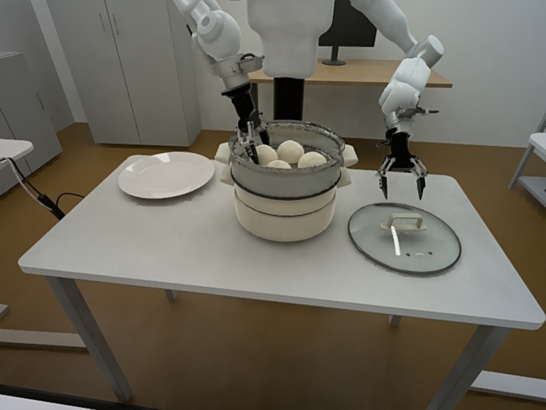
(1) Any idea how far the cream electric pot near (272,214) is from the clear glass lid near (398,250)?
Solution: It comes to 12.6 in.
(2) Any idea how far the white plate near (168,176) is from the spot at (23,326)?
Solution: It comes to 42.7 in.
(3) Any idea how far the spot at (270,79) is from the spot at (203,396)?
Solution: It comes to 75.1 in.
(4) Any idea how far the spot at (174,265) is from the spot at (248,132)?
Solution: It comes to 14.7 in.
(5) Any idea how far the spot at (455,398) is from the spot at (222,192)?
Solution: It comes to 35.2 in.
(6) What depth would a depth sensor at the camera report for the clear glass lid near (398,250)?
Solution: It's 30.7 in away.
